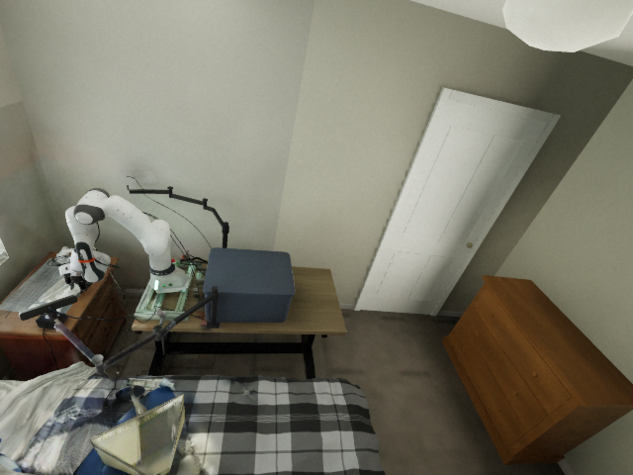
The estimated depth of the drawer near 97,334 from the camera is 2.04 m.
Taking depth into account, the surface at 332,376 and the surface at 262,220 are 1.36 m apart.
Seen from the camera, the surface at 335,210 lies at a depth of 2.44 m.
The camera is separated from the surface at 268,107 by 1.95 m.
Along the camera's viewing axis, the surface at 332,376 is 2.45 m out.
From the viewpoint of this photo, the surface at 54,43 is 1.66 m away.
Along the camera's viewing axis, the surface at 262,220 is 2.42 m out.
